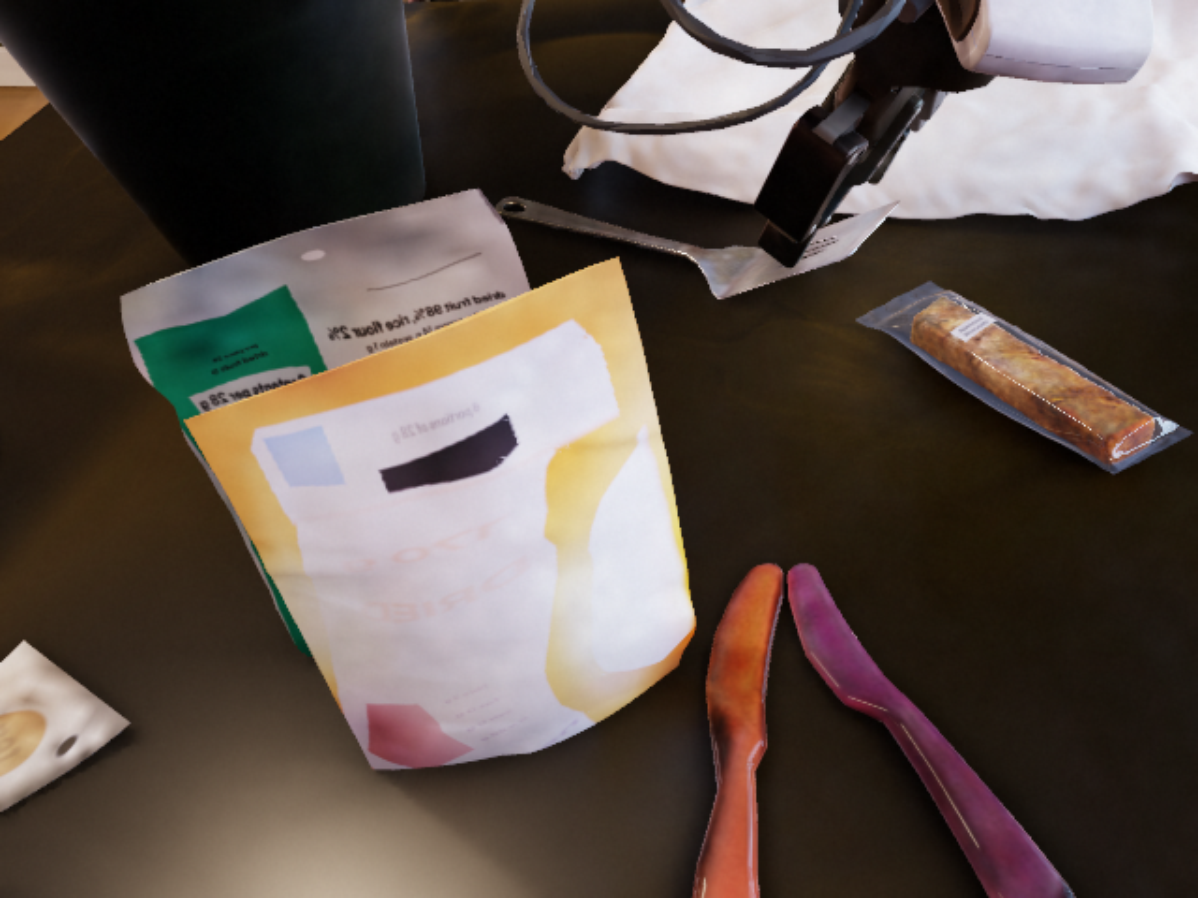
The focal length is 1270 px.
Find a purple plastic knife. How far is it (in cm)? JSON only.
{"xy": [1002, 867], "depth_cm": 41.5}
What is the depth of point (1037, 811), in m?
0.43
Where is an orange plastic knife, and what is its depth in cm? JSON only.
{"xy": [732, 848], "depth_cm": 43.8}
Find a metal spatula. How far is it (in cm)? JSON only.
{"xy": [736, 272], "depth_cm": 69.5}
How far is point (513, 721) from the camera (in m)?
0.48
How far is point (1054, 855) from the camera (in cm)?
42.3
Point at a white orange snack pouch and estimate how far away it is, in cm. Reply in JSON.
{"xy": [397, 485], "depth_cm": 40.3}
